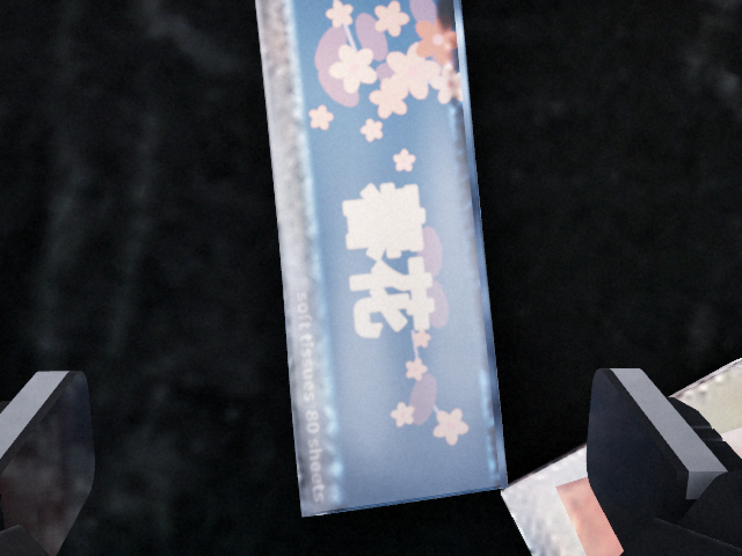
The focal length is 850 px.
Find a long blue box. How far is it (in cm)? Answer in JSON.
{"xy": [373, 353], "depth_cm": 20.2}
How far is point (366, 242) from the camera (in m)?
0.203
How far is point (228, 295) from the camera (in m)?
0.237
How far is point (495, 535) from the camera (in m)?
0.235
